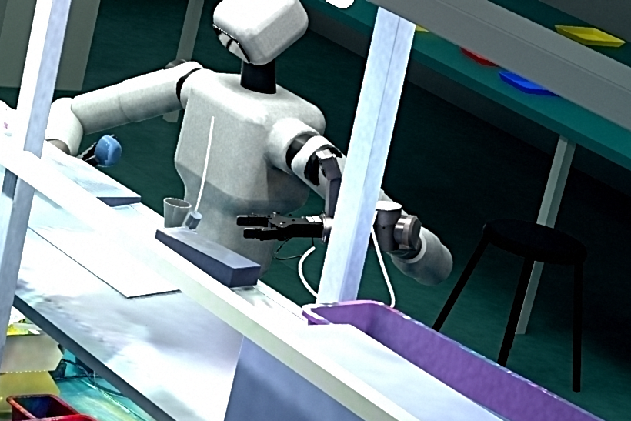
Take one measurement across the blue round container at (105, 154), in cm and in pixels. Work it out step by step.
Real size ~ 5.9 cm
Endpoints: (100, 166), (114, 138)
Apparent size = sqrt((114 - 100)**2 + (166 - 138)**2) = 31 px
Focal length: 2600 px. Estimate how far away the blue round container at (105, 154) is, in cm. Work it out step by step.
Depth = focal length * real size / apparent size = 2600 * 5.9 / 31 = 494.8 cm
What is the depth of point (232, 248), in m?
5.202
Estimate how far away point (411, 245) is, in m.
4.803
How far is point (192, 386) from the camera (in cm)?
369.1
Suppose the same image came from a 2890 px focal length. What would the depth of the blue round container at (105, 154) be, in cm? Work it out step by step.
Depth = focal length * real size / apparent size = 2890 * 5.9 / 31 = 550.0 cm
